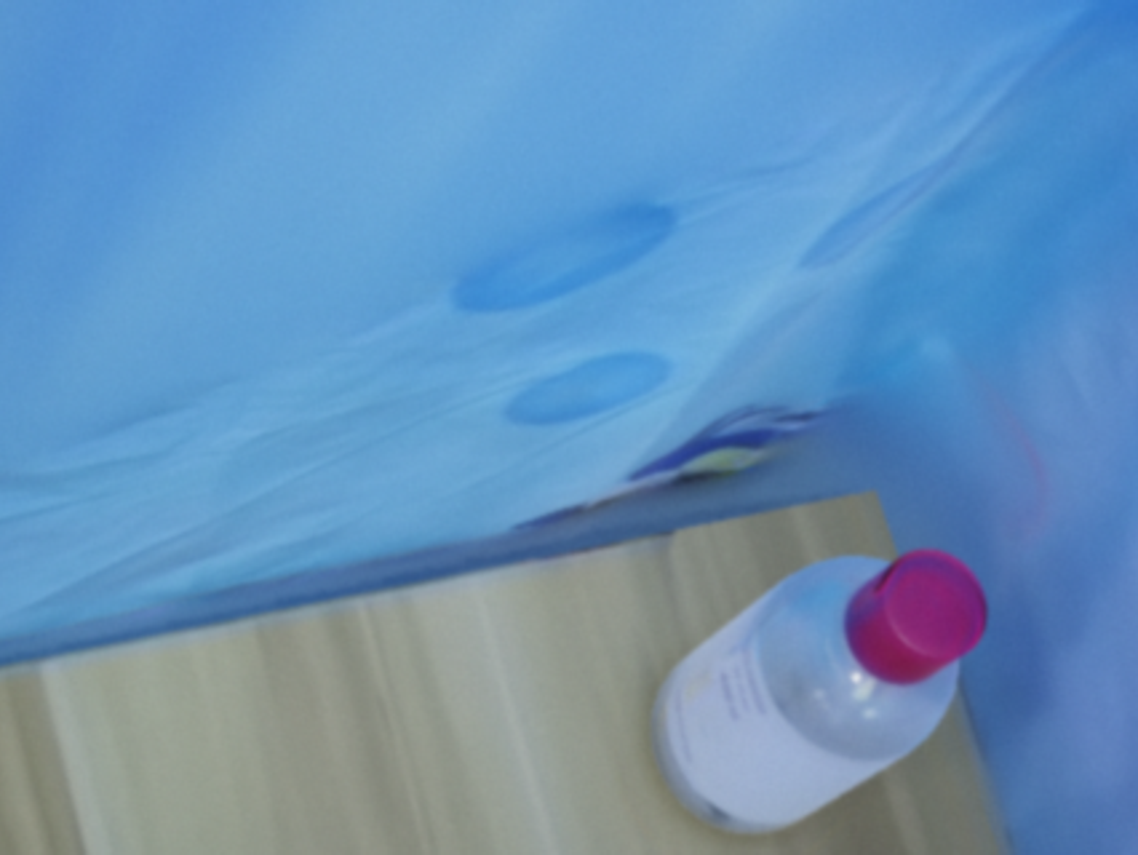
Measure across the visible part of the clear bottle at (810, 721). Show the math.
Physical size ≈ 7.4 cm
Edges: (737, 616), (856, 785)
Size in pixels = √((856 − 737)² + (785 − 616)²) = 207 px
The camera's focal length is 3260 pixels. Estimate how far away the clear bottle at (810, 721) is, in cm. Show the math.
Distance = focal length × physical size ÷ size in pixels = 3260 × 7.4 ÷ 207 = 116.5 cm
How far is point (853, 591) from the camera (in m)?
1.134
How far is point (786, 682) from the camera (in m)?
1.134
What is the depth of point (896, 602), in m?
1.096
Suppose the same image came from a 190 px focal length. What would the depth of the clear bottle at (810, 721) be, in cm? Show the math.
Distance = focal length × physical size ÷ size in pixels = 190 × 7.4 ÷ 207 = 6.8 cm
